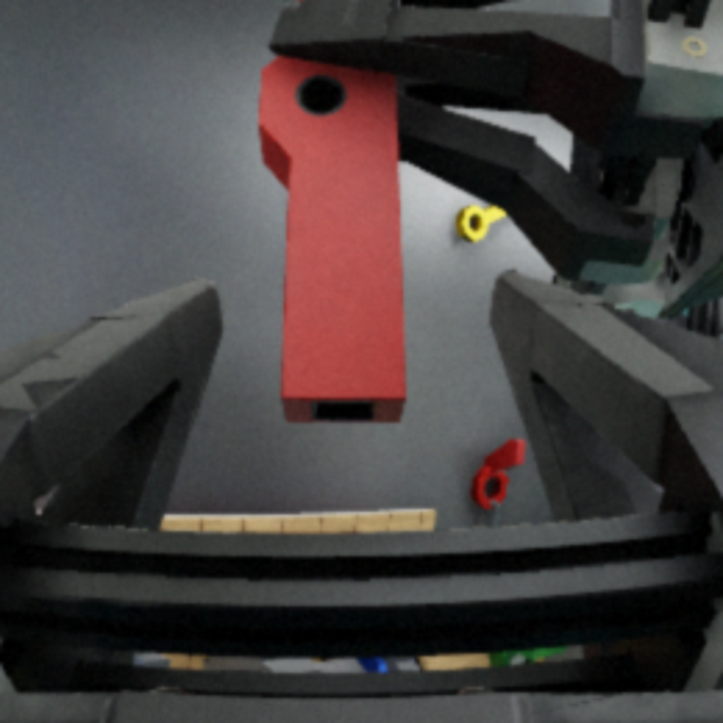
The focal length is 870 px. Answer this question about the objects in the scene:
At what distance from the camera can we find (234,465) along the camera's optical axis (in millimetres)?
428

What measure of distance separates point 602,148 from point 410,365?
0.34 m

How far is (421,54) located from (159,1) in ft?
0.86

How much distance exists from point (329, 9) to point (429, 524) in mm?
328

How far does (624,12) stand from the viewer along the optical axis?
5.61 inches

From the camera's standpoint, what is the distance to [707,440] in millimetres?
85

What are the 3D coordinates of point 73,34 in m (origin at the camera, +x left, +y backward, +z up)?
(0.130, -0.356, 0.142)

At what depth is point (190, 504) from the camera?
16.35 inches

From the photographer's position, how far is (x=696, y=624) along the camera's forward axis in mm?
87

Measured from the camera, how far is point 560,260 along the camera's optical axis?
202 millimetres

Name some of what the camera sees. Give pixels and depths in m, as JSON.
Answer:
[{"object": "red bar", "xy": [337, 348], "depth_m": 0.158}]

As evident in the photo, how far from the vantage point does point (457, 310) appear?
50.8 cm

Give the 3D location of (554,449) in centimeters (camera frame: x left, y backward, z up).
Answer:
(-3.0, -13.3, -1.4)

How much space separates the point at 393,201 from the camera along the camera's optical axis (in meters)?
0.17

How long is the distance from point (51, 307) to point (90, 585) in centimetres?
30.5
